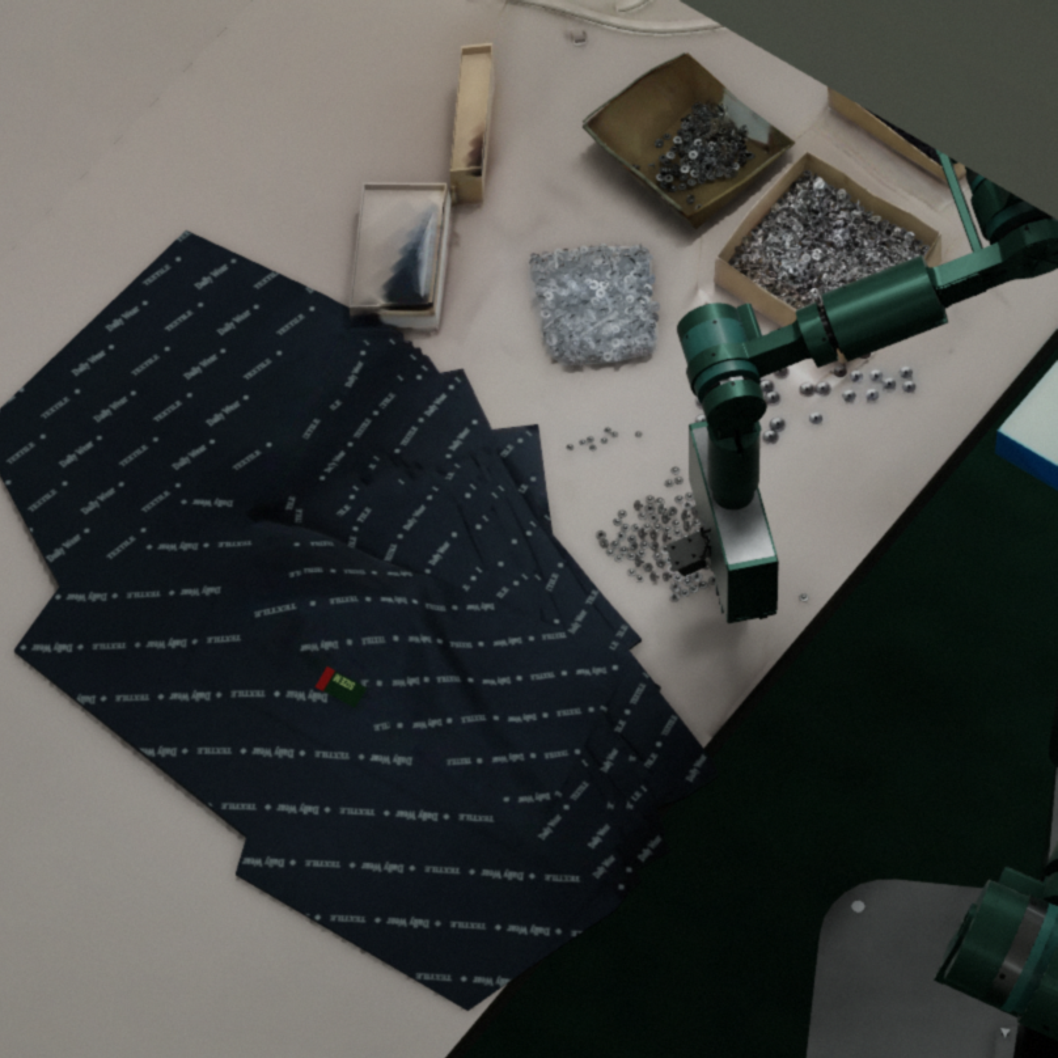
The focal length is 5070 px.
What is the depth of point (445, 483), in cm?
448.9
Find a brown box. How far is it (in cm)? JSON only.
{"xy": [853, 115], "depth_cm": 467.2}
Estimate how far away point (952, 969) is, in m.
3.389
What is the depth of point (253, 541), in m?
4.451
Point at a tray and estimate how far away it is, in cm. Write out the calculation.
Location: (418, 238)
Endpoints: (355, 251), (444, 260)
Span in pixels = √((444 - 355)² + (260 - 251)²) = 89 px
Actual span ≈ 8.2 cm
Distance = focal length × actual span / span in pixels = 5070 × 8.2 / 89 = 467.1 cm
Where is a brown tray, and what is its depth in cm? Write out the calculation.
Location: (673, 91)
Endpoints: (633, 80), (742, 189)
Span in pixels = √((742 - 633)² + (189 - 80)²) = 154 px
Actual span ≈ 14.9 cm
Distance = focal length × actual span / span in pixels = 5070 × 14.9 / 154 = 490.5 cm
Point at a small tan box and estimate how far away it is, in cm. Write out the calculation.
Location: (461, 170)
Endpoints: (464, 205), (479, 44)
Span in pixels = √((479 - 464)² + (205 - 44)²) = 162 px
Actual span ≈ 15.5 cm
Distance = focal length × actual span / span in pixels = 5070 × 15.5 / 162 = 485.1 cm
